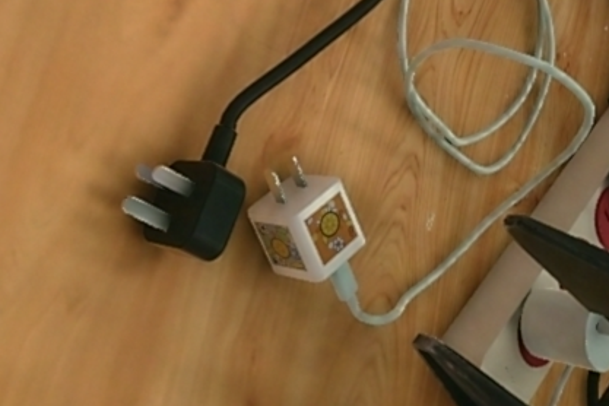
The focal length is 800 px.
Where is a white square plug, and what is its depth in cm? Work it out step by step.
Location: (304, 240)
Endpoints: (259, 237), (347, 197)
Apparent size = √((347 − 259)² + (237 − 197)²) = 97 px
Actual size ≈ 4.1 cm
Depth = focal length × actual size / apparent size = 800 × 4.1 / 97 = 33.8 cm
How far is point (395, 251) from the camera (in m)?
0.395
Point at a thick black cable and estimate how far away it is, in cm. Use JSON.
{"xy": [316, 44], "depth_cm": 32.5}
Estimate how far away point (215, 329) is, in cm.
33.2
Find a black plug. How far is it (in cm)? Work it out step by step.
Location: (205, 206)
Endpoints: (138, 163), (243, 202)
Apparent size = √((243 − 138)² + (202 − 163)²) = 112 px
Actual size ≈ 4.2 cm
Depth = focal length × actual size / apparent size = 800 × 4.2 / 112 = 30.0 cm
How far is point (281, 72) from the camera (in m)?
0.318
